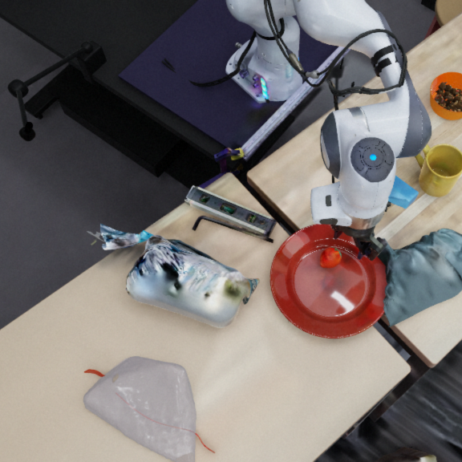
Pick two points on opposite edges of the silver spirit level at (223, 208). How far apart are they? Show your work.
Actual size ≈ 20.7 cm
Endpoints: (187, 193), (273, 229)
Size in the image = √((273 − 187)² + (229 − 193)²) = 93 px
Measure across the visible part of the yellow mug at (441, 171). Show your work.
Actual size ≈ 11.9 cm
Endpoints: (437, 144), (445, 194)
Size in the image = √((445 − 437)² + (194 − 144)²) = 51 px
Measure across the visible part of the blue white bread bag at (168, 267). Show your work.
Actual size ≈ 15.3 cm
Endpoints: (156, 307), (178, 239)
Size in the image = √((178 − 156)² + (307 − 239)²) = 71 px
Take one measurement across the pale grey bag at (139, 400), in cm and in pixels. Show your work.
Actual size ≈ 19.8 cm
Endpoints: (124, 358), (159, 454)
Size in the image = √((159 − 124)² + (454 − 358)²) = 102 px
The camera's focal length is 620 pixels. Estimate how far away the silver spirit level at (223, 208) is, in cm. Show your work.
Distance from the camera = focal length × actual size ÷ size in the image = 620 × 20.7 ÷ 93 = 138.0 cm
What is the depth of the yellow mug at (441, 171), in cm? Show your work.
Distance from the camera = focal length × actual size ÷ size in the image = 620 × 11.9 ÷ 51 = 144.7 cm
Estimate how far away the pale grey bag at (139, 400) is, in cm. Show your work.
Distance from the camera = focal length × actual size ÷ size in the image = 620 × 19.8 ÷ 102 = 120.4 cm
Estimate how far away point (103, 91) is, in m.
2.40
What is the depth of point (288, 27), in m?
1.57
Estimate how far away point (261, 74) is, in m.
1.69
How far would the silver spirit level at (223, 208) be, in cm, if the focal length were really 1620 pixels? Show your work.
Distance from the camera = focal length × actual size ÷ size in the image = 1620 × 20.7 ÷ 93 = 360.6 cm
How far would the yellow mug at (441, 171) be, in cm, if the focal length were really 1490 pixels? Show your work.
Distance from the camera = focal length × actual size ÷ size in the image = 1490 × 11.9 ÷ 51 = 347.7 cm
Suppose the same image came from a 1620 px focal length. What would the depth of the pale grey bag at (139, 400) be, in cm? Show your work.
Distance from the camera = focal length × actual size ÷ size in the image = 1620 × 19.8 ÷ 102 = 314.5 cm
